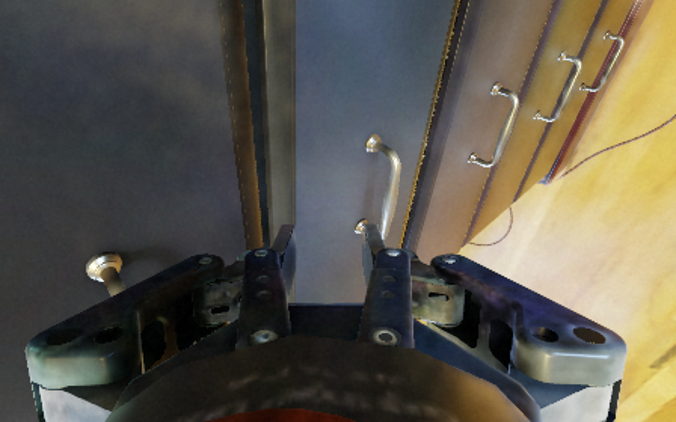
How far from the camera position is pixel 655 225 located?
3.050 feet

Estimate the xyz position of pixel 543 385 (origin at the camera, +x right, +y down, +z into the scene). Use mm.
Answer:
(45, 38, 85)

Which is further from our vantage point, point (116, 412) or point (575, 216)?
point (575, 216)

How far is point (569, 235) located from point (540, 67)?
75.4cm

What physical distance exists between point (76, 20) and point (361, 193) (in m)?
0.251

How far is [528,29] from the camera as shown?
0.416 m

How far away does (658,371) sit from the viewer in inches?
42.71

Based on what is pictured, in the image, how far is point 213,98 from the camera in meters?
0.190

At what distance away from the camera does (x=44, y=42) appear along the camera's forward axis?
13.1 centimetres

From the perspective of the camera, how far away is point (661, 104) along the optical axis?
0.817 metres

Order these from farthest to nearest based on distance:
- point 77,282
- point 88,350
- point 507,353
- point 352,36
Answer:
point 352,36 → point 77,282 → point 507,353 → point 88,350

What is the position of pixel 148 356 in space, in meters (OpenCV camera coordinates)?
(-0.055, 0.042, 0.111)

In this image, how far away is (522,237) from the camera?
1209 mm

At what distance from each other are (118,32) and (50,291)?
130 millimetres

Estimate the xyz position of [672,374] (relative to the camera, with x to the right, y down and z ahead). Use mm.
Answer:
(908, 440, 1061)

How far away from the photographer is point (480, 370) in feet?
0.266

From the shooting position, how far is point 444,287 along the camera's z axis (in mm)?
126

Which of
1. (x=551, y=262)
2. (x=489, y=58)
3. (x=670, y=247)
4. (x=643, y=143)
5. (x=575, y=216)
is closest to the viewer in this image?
(x=489, y=58)

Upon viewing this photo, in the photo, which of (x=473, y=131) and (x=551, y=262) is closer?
(x=473, y=131)

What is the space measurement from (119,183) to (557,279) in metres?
1.297

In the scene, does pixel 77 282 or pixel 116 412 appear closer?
pixel 116 412

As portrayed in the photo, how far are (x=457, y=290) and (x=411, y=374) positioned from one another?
0.091 metres

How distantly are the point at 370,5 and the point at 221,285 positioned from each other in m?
0.200
